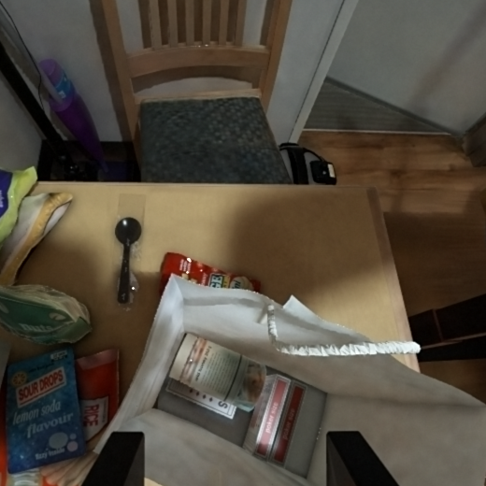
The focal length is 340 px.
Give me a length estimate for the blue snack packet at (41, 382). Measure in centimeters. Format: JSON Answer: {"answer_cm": 12.3}
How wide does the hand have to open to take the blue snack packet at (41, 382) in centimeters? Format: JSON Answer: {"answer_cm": 8.7}
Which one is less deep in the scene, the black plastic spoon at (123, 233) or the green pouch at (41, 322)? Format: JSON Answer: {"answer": "green pouch"}
